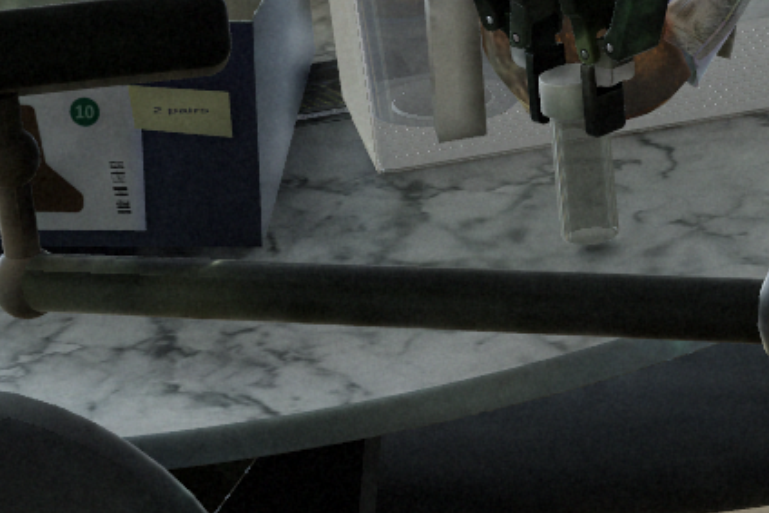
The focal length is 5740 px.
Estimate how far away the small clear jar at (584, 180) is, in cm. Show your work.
Physical size ≈ 6.4 cm
Opposite edges: (579, 120), (591, 244)
Size in pixels = √((591 - 579)² + (244 - 120)²) = 125 px
Distance from the camera = focal length × physical size / size in pixels = 5740 × 6.4 / 125 = 293.9 cm
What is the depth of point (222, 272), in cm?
207.0
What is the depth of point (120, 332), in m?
2.794
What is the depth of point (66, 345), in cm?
278.7
